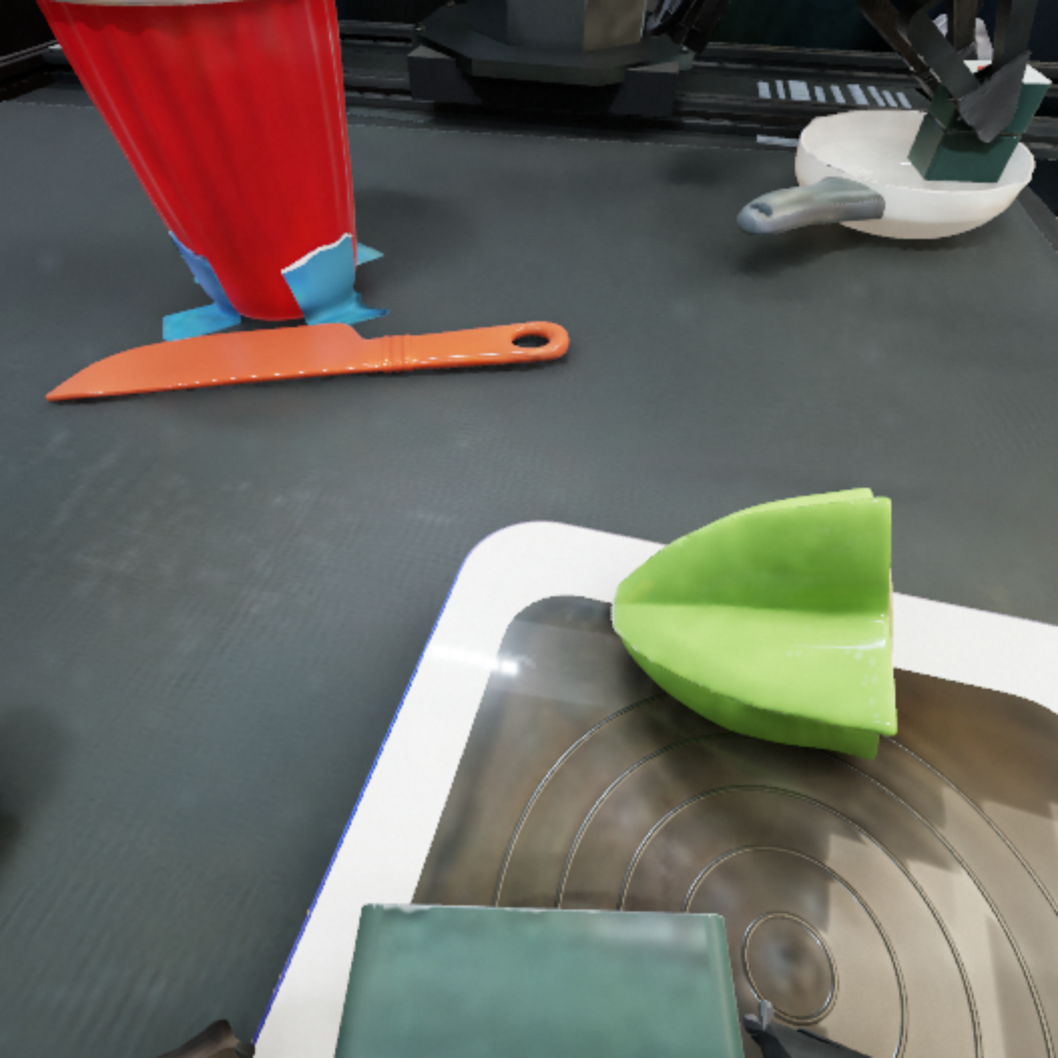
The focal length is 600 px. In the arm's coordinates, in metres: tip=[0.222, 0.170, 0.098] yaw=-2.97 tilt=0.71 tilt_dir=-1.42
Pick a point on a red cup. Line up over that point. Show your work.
Red cup: at (249, 17)
Where the gripper would land: (503, 1045)
Error right in the picture ≈ -0.084 m
Error up in the picture ≈ 0.239 m
Picture right, in the arm's axes = (cos(yaw), sin(yaw)) = (cos(-2.97), sin(-2.97)) = (-0.985, -0.171)
Picture up, in the arm's axes = (-sin(yaw), cos(yaw)) = (0.171, -0.985)
Move = error right × picture right + error up × picture up = -0.084 × (-0.985, -0.171) + 0.239 × (0.171, -0.985) = (0.124, -0.221) m
New position = tip + move = (0.222, 0.170) + (0.124, -0.221) = (0.346, -0.051) m
Distance to move = √(0.124² + (-0.221)²) = 0.253 m
Lined up before moving (within 0.02 m)? 0.253 ≥ 0.02, so no
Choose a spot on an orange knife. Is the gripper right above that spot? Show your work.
Orange knife: at (324, 348)
Where the gripper would land: (503, 1045)
Error right in the picture ≈ -0.081 m
Error up in the picture ≈ 0.217 m
Picture right, in the arm's axes = (cos(yaw), sin(yaw)) = (cos(-2.97), sin(-2.97)) = (-0.985, -0.171)
Picture up, in the arm's axes = (-sin(yaw), cos(yaw)) = (0.171, -0.985)
Move = error right × picture right + error up × picture up = -0.081 × (-0.985, -0.171) + 0.217 × (0.171, -0.985) = (0.117, -0.200) m
New position = tip + move = (0.222, 0.170) + (0.117, -0.200) = (0.339, -0.030) m
Distance to move = √(0.117² + (-0.200)²) = 0.232 m
Lined up (within 0.02 m)? 0.232 ≥ 0.02, so no
